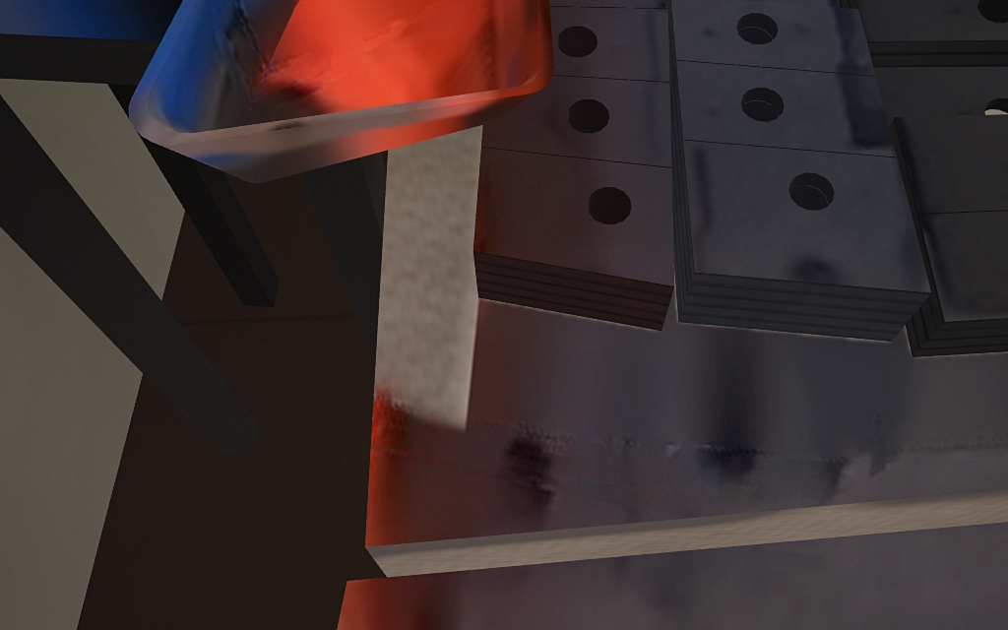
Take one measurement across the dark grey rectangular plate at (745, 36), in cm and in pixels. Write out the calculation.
Actual span ≈ 8.8 cm
Endpoints: (670, 35), (866, 39)
Span in pixels = √((866 - 670)² + (39 - 35)²) = 196 px
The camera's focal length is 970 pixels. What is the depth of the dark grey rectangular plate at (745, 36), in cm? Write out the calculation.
Distance = focal length · actual span / span in pixels = 970 · 8.8 / 196 = 43.6 cm
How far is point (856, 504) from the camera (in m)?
0.401
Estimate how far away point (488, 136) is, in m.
0.428
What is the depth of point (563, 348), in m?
0.432
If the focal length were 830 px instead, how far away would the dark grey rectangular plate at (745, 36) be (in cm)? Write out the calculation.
Distance = focal length · actual span / span in pixels = 830 · 8.8 / 196 = 37.3 cm
